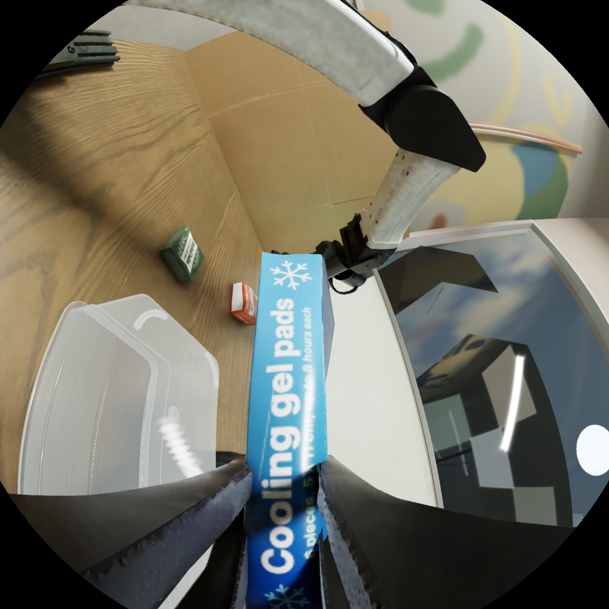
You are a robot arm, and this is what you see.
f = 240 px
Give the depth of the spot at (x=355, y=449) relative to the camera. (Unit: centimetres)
~47.7 centimetres
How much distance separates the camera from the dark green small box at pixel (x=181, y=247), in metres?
~0.295 metres
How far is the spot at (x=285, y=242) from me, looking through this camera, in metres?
~0.844 metres
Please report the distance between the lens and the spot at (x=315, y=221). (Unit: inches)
~30.9 inches
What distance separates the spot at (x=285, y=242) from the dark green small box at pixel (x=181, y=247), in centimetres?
~57.6 centimetres
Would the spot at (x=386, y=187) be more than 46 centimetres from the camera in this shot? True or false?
false
